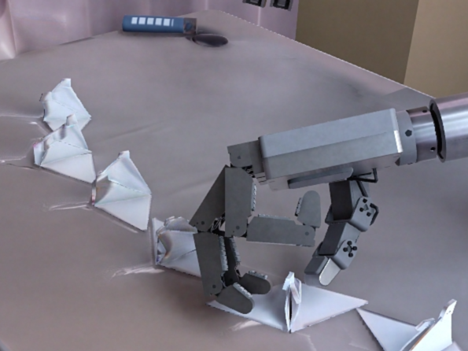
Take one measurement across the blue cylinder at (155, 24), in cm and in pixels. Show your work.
Actual size ≈ 10.2 cm
Opposite edges: (122, 23), (183, 25)
Size in pixels = √((183 - 122)² + (25 - 23)²) = 61 px
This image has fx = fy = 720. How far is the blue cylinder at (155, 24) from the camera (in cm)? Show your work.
Depth = focal length · actual size / size in pixels = 720 · 10.2 / 61 = 120.4 cm
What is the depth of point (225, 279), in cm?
60.4
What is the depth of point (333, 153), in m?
0.528
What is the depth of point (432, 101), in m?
0.559
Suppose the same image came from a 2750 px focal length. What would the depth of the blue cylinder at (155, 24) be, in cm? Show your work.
Depth = focal length · actual size / size in pixels = 2750 · 10.2 / 61 = 459.8 cm
